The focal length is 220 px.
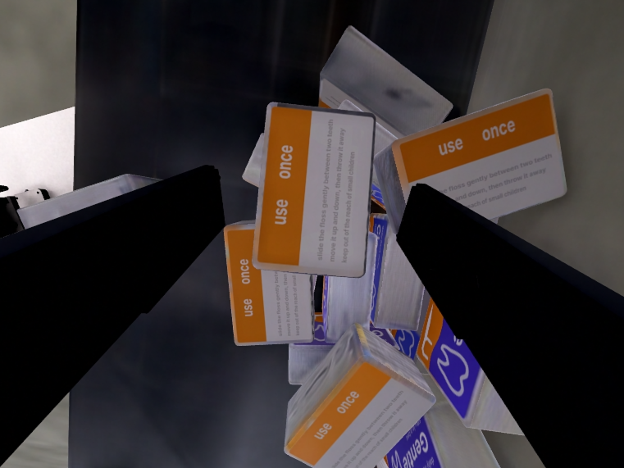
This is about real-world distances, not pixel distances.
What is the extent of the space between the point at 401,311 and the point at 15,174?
38.64 inches

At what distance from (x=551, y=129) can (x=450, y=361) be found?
0.445 feet

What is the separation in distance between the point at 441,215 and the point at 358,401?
0.408 ft

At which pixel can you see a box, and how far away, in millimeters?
[304,188], 108 millimeters

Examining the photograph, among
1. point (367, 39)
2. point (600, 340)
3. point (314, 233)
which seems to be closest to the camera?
point (600, 340)

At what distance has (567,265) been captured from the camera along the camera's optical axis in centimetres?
3.8

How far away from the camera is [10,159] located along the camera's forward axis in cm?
58.1

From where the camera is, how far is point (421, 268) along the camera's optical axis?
73 millimetres

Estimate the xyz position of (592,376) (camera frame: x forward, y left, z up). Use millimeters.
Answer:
(30, -39, -20)

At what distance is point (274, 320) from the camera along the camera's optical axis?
0.491ft

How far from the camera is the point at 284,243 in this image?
0.349ft

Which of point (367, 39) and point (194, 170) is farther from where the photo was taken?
point (367, 39)

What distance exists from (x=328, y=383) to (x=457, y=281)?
118 mm

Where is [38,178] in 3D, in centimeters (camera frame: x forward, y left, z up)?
(58.6, 73.1, 14.9)

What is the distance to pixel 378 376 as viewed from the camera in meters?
0.13

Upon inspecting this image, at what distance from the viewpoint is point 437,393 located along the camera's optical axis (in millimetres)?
147

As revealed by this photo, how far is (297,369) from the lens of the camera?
0.17 metres

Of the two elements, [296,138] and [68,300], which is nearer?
[68,300]
